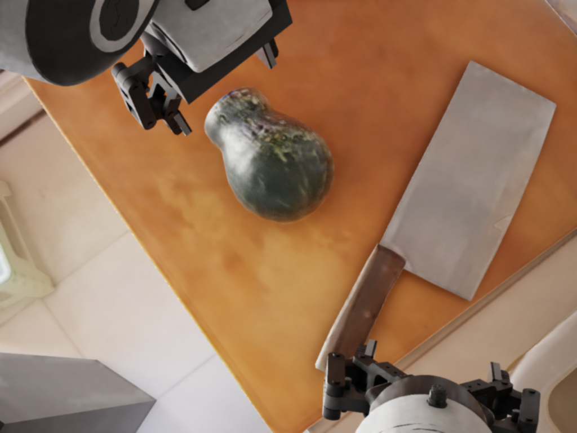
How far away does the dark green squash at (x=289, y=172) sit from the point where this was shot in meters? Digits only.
0.730
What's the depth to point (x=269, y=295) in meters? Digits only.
0.804
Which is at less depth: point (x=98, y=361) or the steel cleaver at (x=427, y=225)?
steel cleaver at (x=427, y=225)
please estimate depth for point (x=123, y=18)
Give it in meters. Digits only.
0.452
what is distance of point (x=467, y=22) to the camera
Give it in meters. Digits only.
0.848
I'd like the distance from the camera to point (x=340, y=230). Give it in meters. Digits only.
0.813
